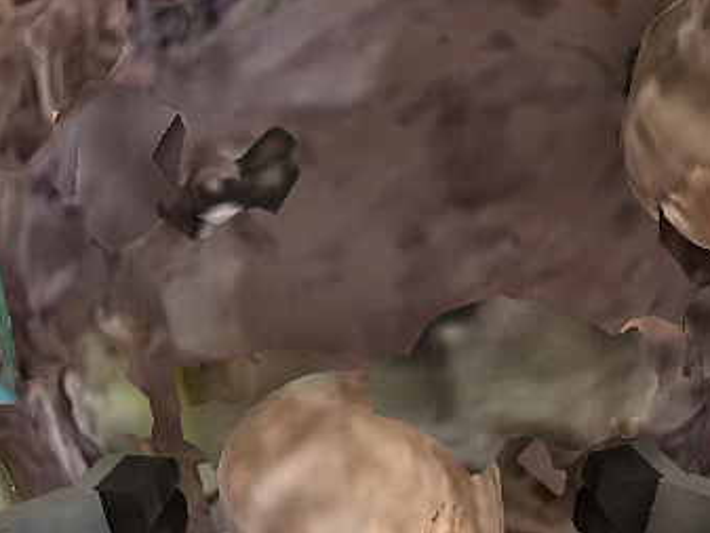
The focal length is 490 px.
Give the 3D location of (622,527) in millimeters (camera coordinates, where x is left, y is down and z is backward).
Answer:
(-46, 43, -66)

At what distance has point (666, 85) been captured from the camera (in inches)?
2.10

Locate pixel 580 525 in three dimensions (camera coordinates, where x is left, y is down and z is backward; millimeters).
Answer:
(-43, 48, -77)

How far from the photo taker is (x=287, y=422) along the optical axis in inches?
2.59

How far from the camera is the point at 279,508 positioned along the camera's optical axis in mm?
59

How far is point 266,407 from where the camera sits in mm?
70

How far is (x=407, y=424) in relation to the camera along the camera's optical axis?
0.225 ft

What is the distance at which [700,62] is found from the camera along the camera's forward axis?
0.159ft

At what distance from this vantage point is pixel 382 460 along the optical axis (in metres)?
0.063

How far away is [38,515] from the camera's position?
5.8 cm
